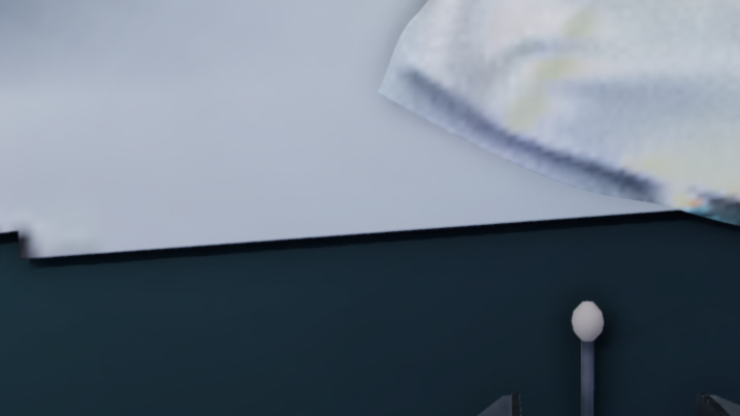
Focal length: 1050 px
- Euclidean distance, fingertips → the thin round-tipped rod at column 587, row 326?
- 4 cm
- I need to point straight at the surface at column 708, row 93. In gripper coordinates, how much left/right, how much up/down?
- Right: 2 cm, up: 4 cm
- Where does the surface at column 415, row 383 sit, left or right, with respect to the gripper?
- Left
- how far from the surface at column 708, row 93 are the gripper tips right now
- 6 cm
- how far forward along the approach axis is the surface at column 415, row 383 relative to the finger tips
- 5 cm
